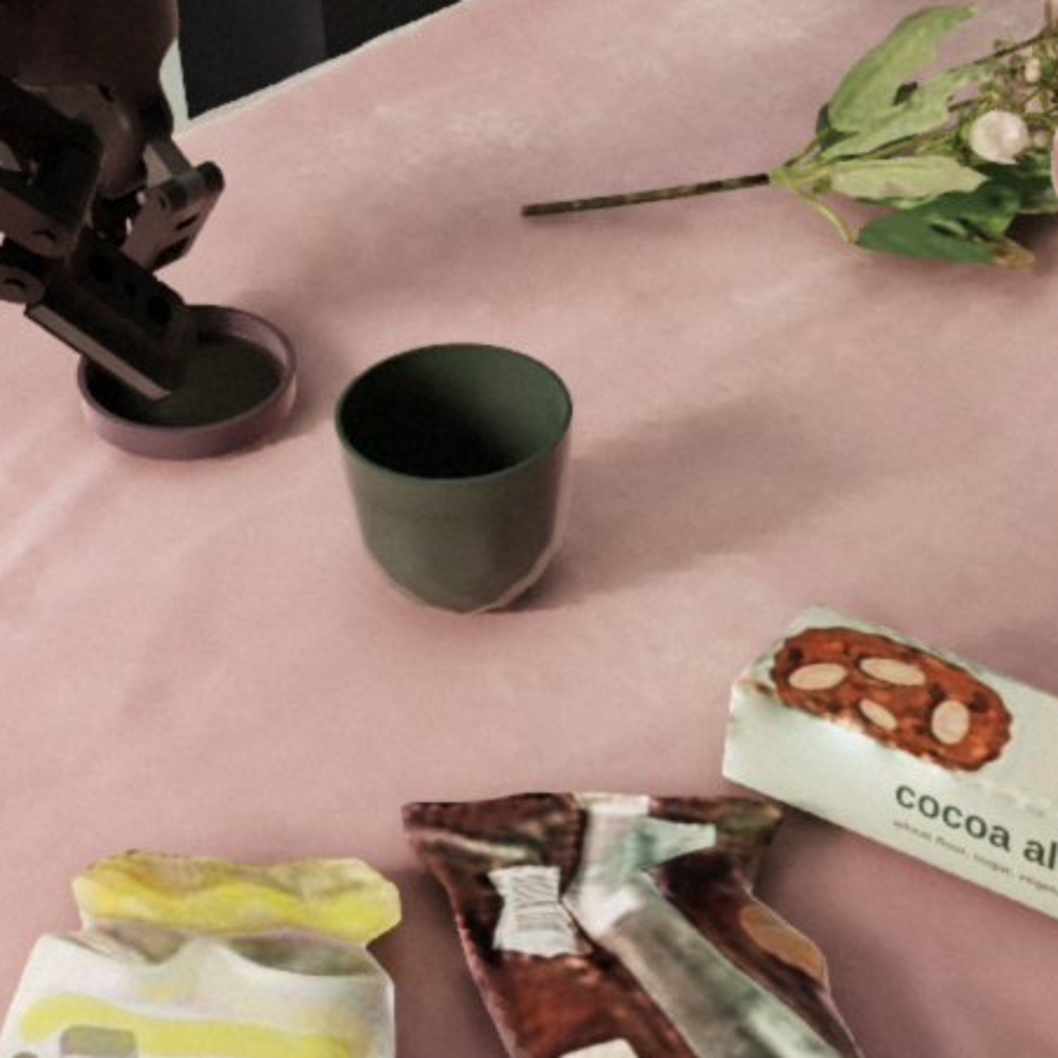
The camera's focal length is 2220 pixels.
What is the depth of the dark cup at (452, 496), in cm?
75.1
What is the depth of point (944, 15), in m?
0.914
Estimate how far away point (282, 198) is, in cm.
97.3
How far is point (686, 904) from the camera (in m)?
0.604
